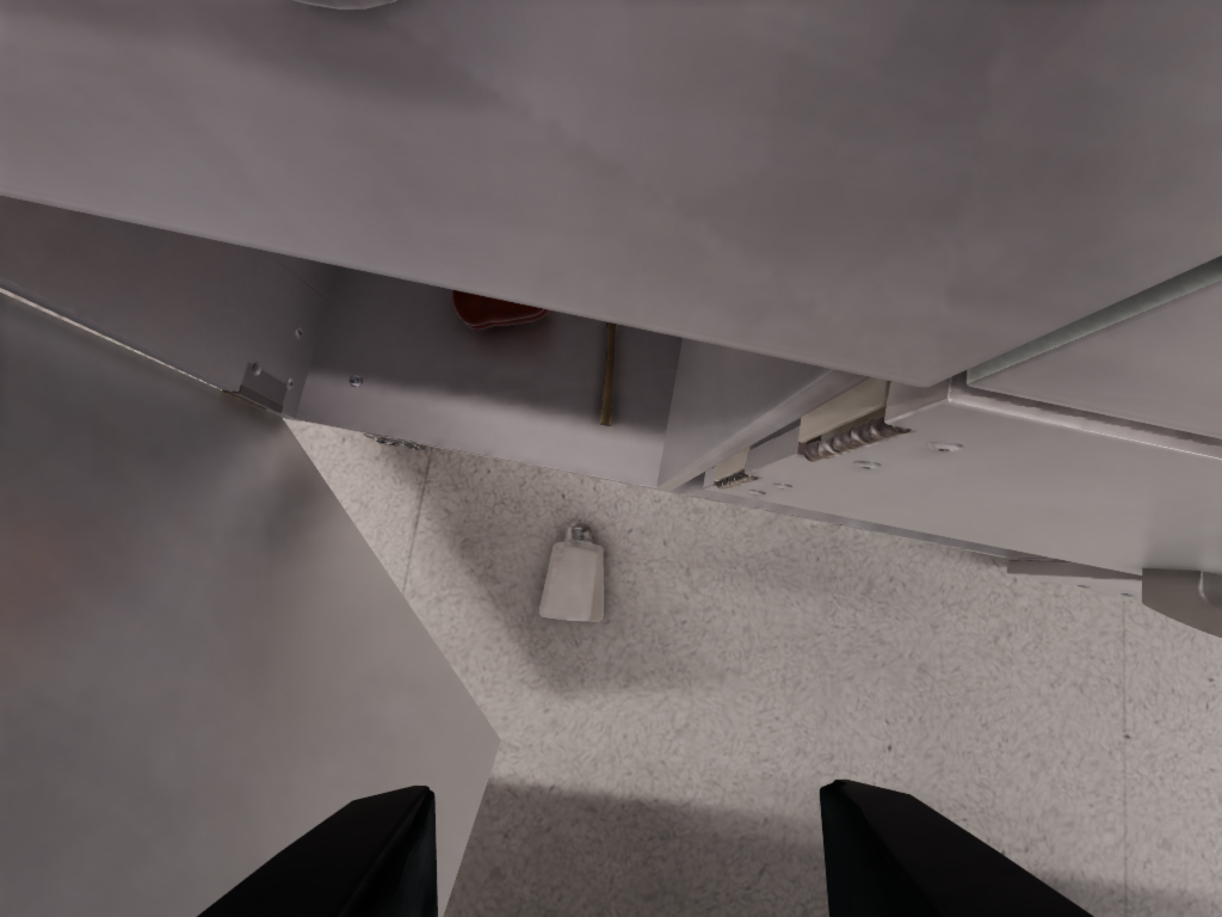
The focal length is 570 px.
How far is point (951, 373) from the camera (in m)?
0.087
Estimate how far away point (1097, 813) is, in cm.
47.4
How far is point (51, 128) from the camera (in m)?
0.066
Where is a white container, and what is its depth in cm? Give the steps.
Position in the image: (567, 579)
Edges: (571, 620), (575, 523)
Size in pixels = sqrt((575 - 571)^2 + (620 - 523)^2) = 97 px
True size: about 7.5 cm
Depth = focal length * true size / size in pixels = 570 * 7.5 / 97 = 44.1 cm
